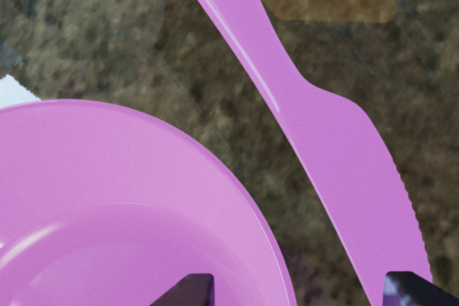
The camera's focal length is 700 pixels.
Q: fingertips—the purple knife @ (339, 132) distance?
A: about 8.4 cm
